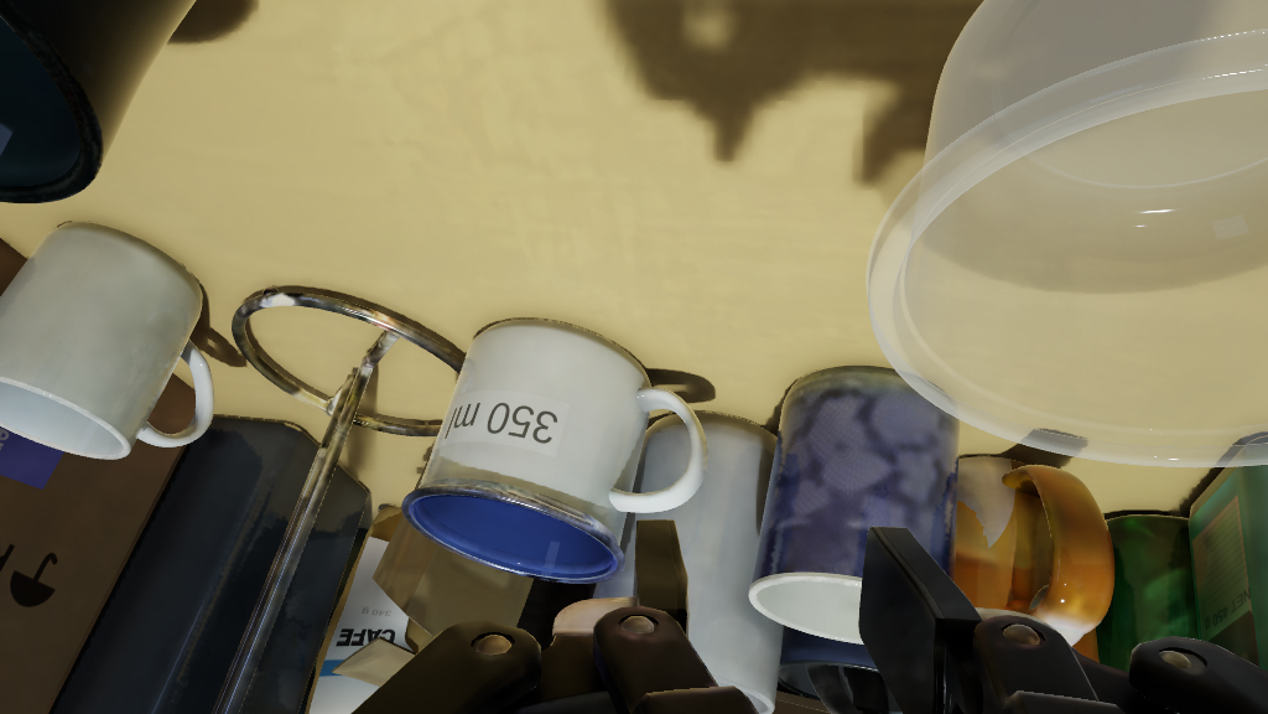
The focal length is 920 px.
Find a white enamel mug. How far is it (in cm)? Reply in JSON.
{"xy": [528, 470], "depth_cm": 36.5}
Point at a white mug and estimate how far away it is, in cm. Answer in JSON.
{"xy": [105, 379], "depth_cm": 39.4}
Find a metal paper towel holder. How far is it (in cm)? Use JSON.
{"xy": [251, 653], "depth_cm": 38.8}
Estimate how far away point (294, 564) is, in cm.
40.9
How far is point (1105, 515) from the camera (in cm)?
44.7
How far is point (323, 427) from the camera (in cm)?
57.3
